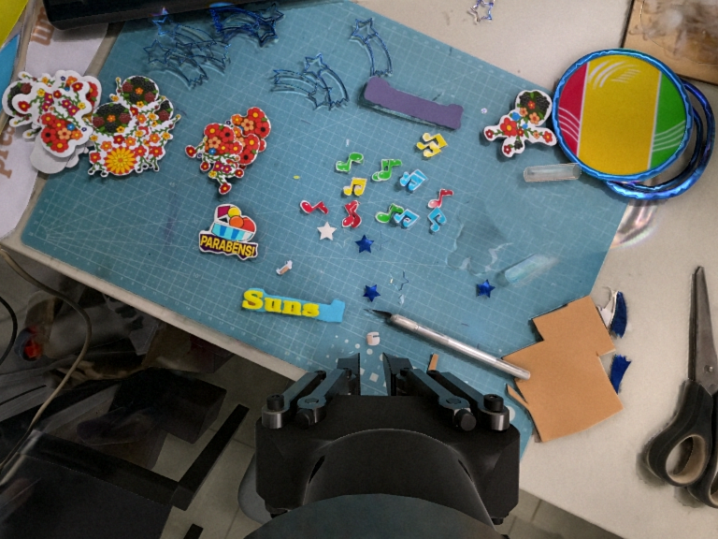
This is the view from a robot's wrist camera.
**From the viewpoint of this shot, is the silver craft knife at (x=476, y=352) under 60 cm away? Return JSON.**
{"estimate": true}

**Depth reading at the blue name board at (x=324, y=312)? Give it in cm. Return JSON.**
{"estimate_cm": 27.0}

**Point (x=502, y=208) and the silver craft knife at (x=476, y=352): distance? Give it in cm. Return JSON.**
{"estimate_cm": 12.1}

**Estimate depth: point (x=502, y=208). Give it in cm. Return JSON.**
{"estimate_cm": 28.6}

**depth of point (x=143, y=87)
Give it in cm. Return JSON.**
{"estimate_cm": 26.1}

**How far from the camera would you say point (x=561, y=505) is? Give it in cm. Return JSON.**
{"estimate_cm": 28.6}

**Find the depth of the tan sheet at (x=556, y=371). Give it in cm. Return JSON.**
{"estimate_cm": 28.1}

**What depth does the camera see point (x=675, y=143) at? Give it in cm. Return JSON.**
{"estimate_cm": 29.0}

